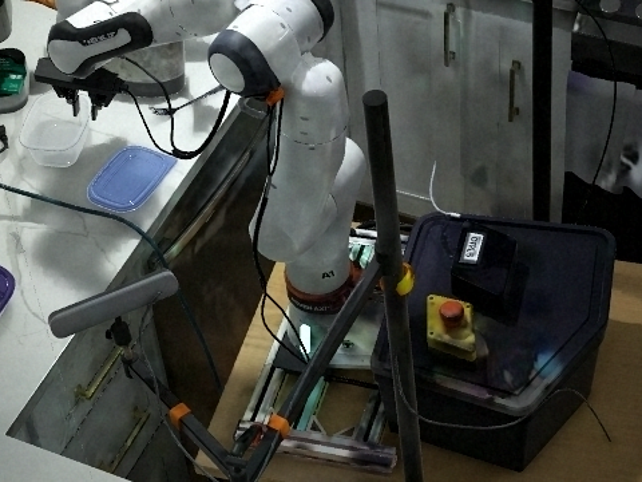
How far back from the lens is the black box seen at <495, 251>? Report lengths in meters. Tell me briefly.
Depth: 2.67 metres.
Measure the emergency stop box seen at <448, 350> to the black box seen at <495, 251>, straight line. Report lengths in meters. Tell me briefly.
0.21 metres
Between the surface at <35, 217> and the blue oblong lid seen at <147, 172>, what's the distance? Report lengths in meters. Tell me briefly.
Estimated: 0.22 metres.
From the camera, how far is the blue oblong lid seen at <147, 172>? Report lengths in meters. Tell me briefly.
Close to 2.96 metres.
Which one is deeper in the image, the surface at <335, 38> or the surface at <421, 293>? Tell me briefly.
Looks like the surface at <335, 38>.
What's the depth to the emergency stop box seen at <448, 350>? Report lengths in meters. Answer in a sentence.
That's 2.56 metres.
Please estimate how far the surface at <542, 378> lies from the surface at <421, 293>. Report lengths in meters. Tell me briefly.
approx 0.26 metres
